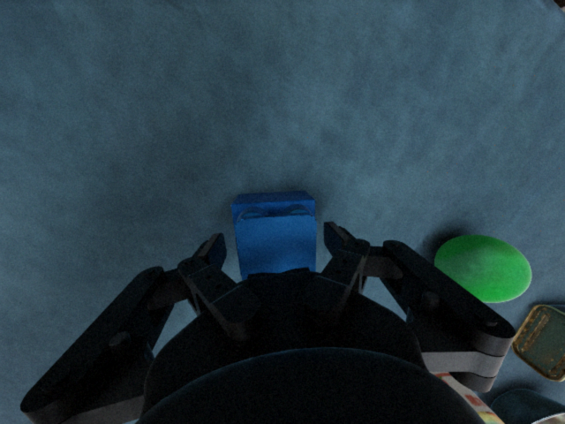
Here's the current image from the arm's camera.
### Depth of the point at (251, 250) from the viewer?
11.5 cm

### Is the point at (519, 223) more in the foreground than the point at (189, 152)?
nope

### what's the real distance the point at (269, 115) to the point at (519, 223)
30.1 cm

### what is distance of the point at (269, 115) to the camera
14.3 cm

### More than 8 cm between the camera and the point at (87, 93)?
yep

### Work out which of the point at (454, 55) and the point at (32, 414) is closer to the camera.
the point at (32, 414)

